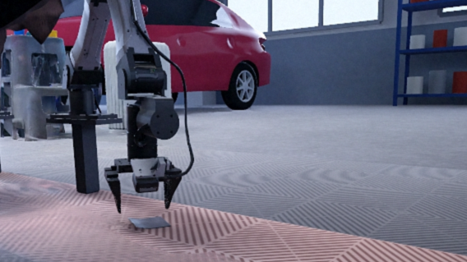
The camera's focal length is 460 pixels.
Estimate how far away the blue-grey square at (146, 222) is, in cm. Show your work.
True size ~ 6.8 cm
Endpoints: (133, 223), (167, 221)
Size in pixels = sqrt((167 - 133)**2 + (223 - 221)**2) = 34 px
Distance = focal length * true size / size in pixels = 460 * 6.8 / 34 = 92.0 cm
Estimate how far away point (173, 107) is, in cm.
79.5
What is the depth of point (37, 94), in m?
2.58
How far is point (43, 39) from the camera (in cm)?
50.9
